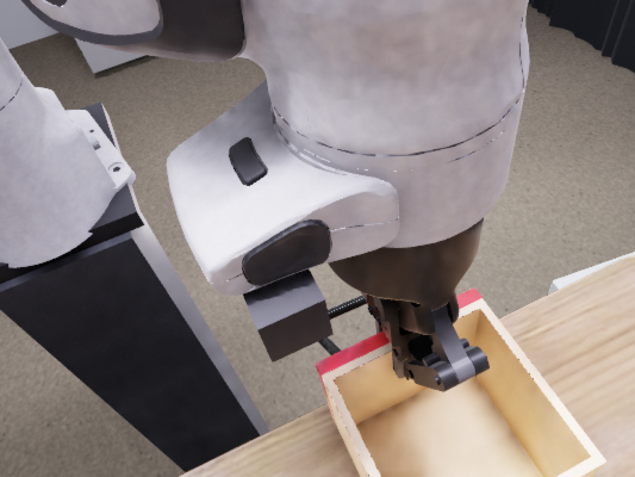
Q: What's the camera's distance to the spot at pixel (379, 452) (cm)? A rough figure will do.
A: 38 cm
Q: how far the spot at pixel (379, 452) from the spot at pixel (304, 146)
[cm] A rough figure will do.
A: 27 cm
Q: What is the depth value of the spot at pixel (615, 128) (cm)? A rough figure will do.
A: 175 cm
